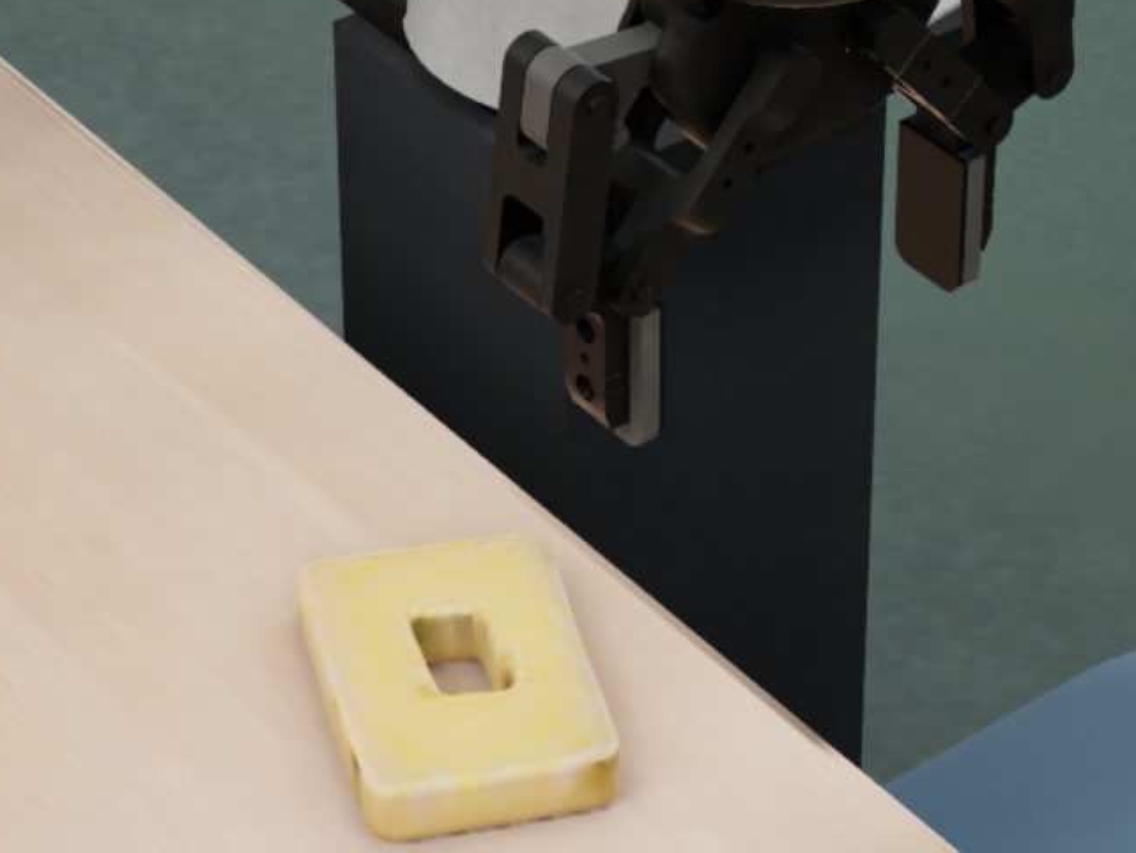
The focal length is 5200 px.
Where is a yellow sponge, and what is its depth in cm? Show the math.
Location: (483, 593)
Edge pixels: (330, 723), (583, 645)
Apparent span = √((583 - 330)² + (723 - 645)²) = 265 px
True span ≈ 7.9 cm
Depth = focal length · true span / apparent span = 5200 · 7.9 / 265 = 155.0 cm
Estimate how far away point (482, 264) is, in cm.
182.2
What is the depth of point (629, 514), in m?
1.85
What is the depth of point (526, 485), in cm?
185.3
